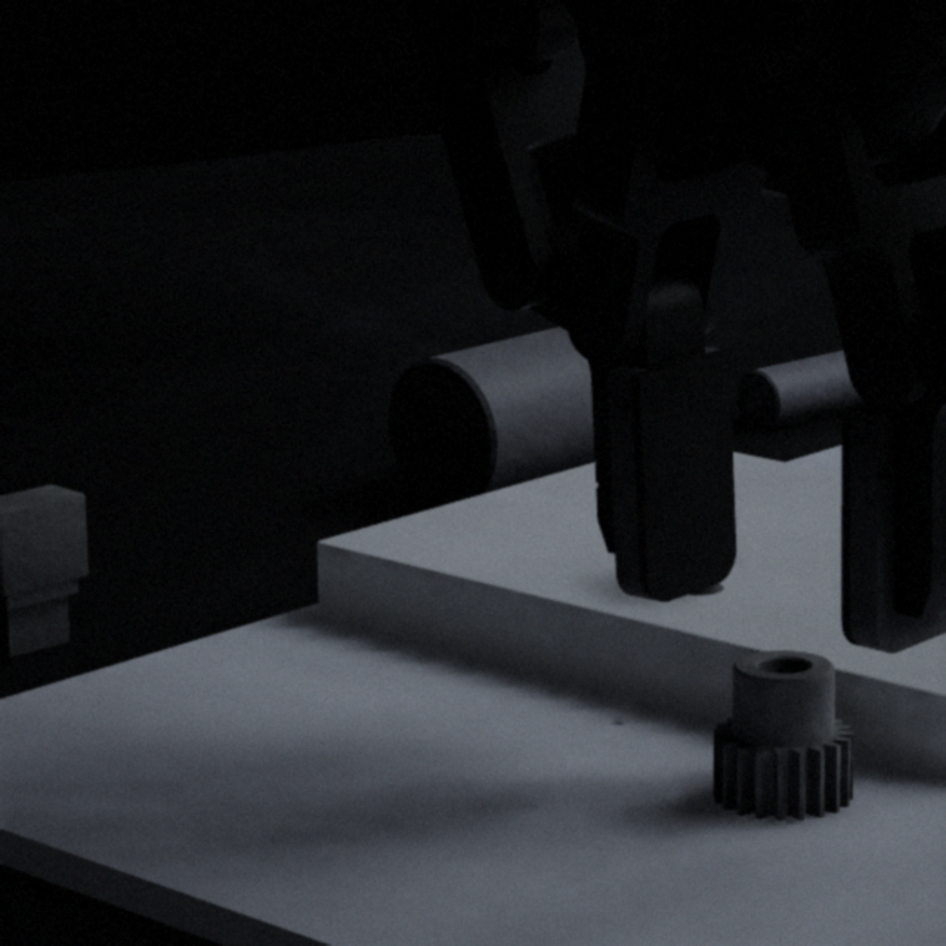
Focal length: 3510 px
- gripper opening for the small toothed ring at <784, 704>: 2.2 cm
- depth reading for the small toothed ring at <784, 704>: 54.5 cm
